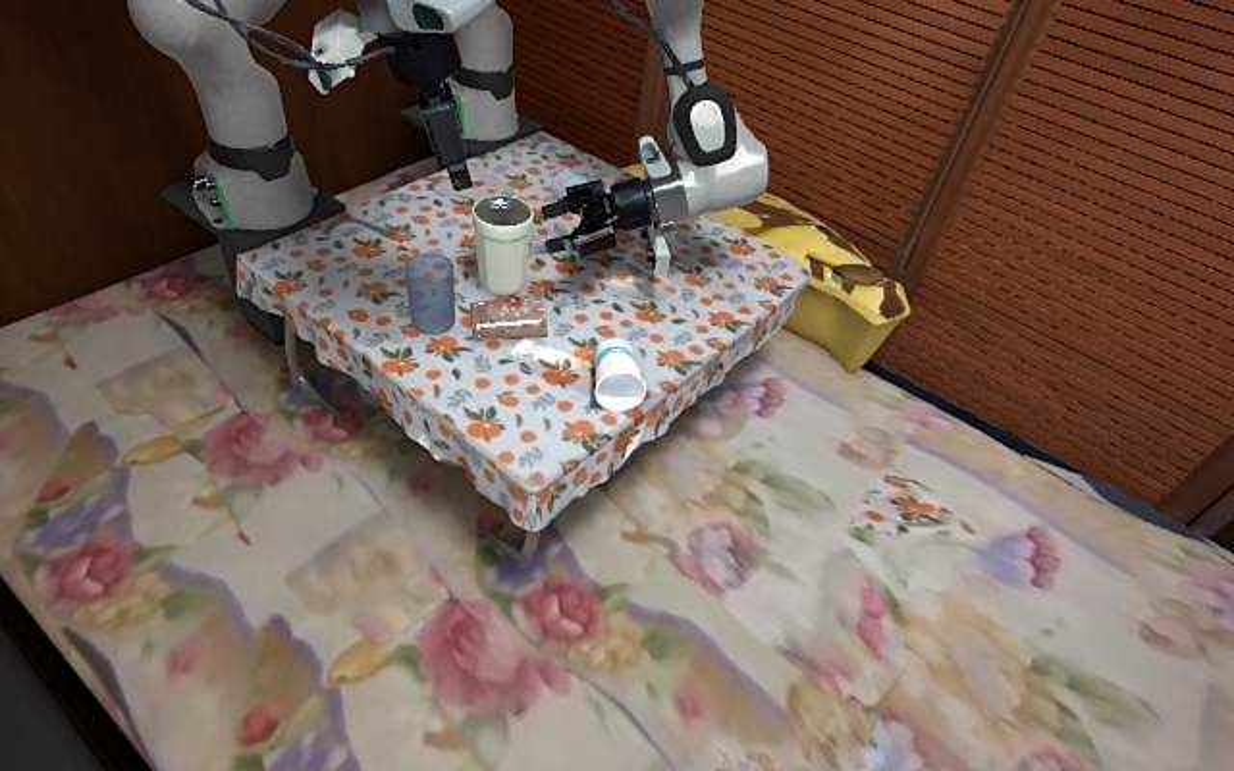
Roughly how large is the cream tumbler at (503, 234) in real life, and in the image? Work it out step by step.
Physical span ≈ 15.0 cm
Edges: (503, 196), (503, 296)
Span in the image = 296 - 196 = 100 px
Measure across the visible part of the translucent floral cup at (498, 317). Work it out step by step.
Physical span ≈ 10.7 cm
Edges: (470, 320), (547, 314)
Span in the image = √((547 - 470)² + (320 - 314)²) = 77 px
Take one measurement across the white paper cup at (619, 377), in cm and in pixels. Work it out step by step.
Physical span ≈ 9.9 cm
Edges: (619, 339), (619, 410)
Span in the image = 410 - 339 = 71 px
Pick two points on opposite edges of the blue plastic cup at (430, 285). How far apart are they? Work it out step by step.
Physical span ≈ 11.8 cm
Edges: (427, 252), (435, 335)
Span in the image = √((435 - 427)² + (335 - 252)²) = 83 px
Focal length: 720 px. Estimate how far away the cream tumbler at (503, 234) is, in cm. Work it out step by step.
Depth = focal length · physical span / span in the image = 720 · 15.0 / 100 = 108.0 cm
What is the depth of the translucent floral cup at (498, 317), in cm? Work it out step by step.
Depth = focal length · physical span / span in the image = 720 · 10.7 / 77 = 100.1 cm
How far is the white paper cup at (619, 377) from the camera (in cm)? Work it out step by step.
Depth = focal length · physical span / span in the image = 720 · 9.9 / 71 = 100.4 cm
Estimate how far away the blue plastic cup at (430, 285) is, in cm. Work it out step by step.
Depth = focal length · physical span / span in the image = 720 · 11.8 / 83 = 102.4 cm
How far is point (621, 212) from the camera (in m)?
1.054
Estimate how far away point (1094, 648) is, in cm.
111.3
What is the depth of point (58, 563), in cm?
99.8
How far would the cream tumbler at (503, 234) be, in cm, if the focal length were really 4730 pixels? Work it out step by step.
Depth = focal length · physical span / span in the image = 4730 · 15.0 / 100 = 709.5 cm
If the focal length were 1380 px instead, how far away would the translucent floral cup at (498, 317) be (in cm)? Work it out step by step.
Depth = focal length · physical span / span in the image = 1380 · 10.7 / 77 = 191.8 cm
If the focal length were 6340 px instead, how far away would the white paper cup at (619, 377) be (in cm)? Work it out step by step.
Depth = focal length · physical span / span in the image = 6340 · 9.9 / 71 = 884.0 cm
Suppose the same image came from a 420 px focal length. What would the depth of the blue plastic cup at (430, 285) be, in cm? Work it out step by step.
Depth = focal length · physical span / span in the image = 420 · 11.8 / 83 = 59.7 cm
